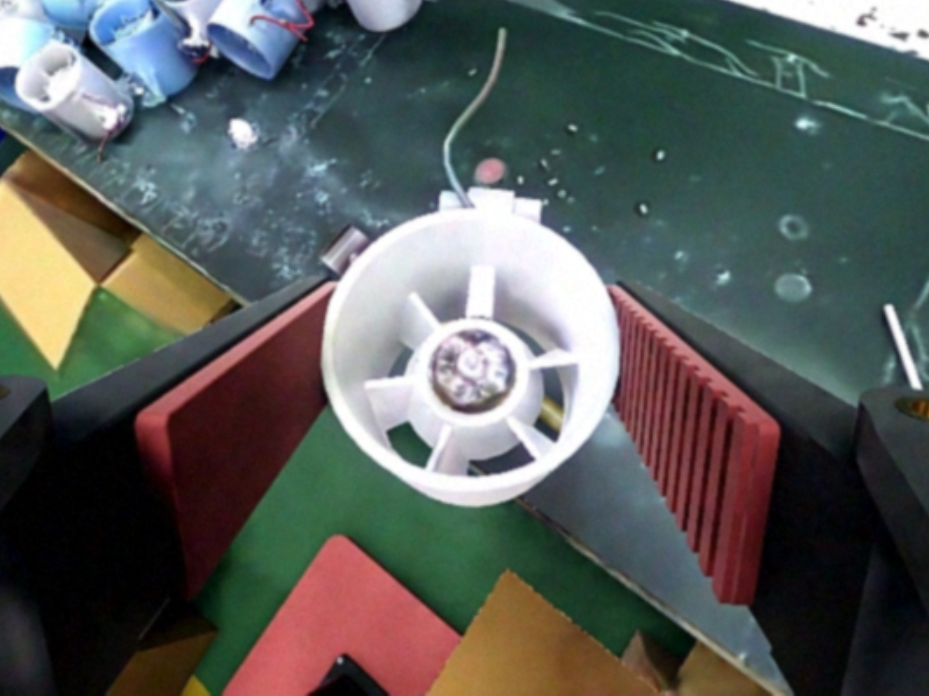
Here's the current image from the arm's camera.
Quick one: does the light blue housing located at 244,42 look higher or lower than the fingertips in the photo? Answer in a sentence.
The light blue housing located at 244,42 is higher in the photo.
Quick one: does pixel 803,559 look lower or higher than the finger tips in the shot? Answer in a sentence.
Pixel 803,559 is lower in the shot.
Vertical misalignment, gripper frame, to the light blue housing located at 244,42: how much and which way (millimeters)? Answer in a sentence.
Go 134 millimeters up.
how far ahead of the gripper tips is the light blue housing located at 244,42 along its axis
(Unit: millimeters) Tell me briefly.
About 365 millimeters.
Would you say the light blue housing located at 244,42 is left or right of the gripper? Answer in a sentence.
It's left for the light blue housing located at 244,42.
